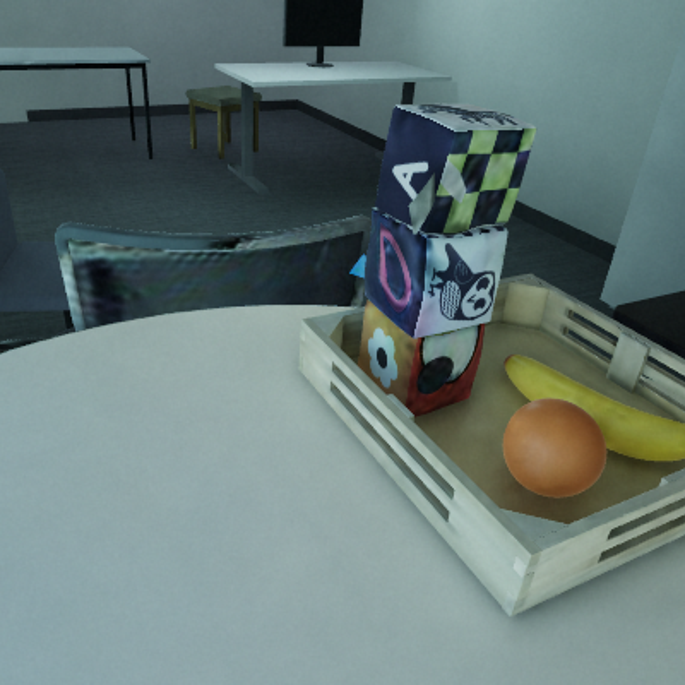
The real width of the soft block at [466, 168] is roughly 4.1 in.
